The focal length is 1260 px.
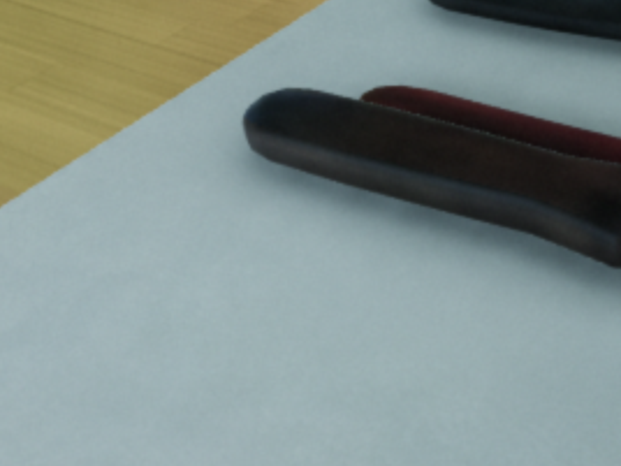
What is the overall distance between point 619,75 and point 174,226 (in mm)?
157

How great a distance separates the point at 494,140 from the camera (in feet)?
1.172

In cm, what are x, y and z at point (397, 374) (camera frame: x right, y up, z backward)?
(2.1, -3.4, -31.0)

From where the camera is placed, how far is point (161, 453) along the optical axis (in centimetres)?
29.5

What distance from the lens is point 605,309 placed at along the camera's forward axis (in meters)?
0.323

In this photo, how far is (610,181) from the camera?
334 millimetres

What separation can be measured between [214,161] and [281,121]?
0.030 meters

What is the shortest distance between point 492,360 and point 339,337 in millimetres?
39

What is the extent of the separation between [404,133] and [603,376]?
3.85 inches

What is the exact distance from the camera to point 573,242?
1.088 feet

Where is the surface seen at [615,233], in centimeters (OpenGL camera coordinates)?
(7.6, 0.0, -32.1)

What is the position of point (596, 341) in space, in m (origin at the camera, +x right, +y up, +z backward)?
(0.070, -0.027, -0.313)

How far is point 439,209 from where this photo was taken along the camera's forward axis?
0.357 meters

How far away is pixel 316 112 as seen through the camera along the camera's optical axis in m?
0.381

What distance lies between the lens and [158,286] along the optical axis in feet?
1.140

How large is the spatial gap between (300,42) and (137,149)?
0.085 metres

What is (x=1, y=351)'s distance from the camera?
1.085ft
